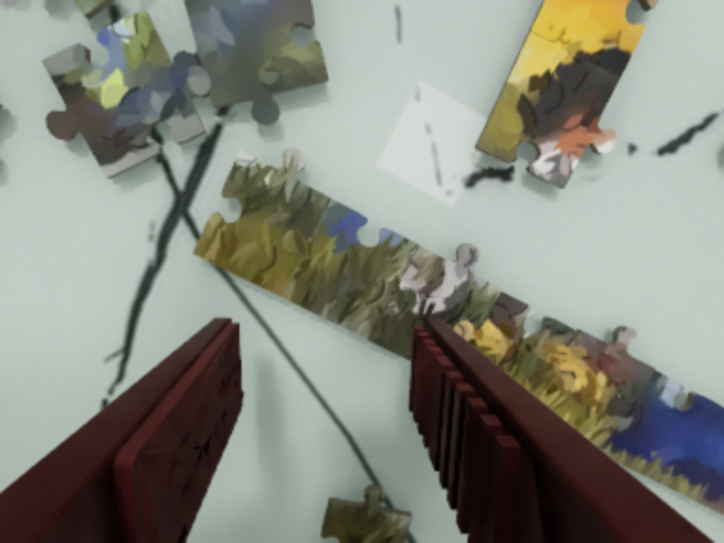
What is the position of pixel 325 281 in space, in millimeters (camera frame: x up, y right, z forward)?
(-3, -11, 97)

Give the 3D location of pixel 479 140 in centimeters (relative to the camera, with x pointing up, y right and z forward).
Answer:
(3.6, 3.1, 9.6)

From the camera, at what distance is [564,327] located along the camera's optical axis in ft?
0.350

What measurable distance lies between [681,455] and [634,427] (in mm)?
20

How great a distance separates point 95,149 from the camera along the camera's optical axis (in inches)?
3.38

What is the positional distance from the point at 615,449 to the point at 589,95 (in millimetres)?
107

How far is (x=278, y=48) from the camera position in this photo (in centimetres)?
8.7

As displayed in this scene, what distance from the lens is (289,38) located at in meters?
0.087

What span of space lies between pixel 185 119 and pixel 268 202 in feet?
0.098

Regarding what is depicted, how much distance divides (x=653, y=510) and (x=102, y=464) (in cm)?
4.9

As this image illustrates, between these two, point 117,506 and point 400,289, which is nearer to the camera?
point 117,506

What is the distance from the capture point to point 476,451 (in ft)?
0.150

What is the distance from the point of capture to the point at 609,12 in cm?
9.4

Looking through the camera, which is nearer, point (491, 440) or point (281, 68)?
point (491, 440)

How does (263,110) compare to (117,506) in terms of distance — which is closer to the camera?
(117,506)

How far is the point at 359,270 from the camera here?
98mm

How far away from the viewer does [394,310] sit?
0.331 ft
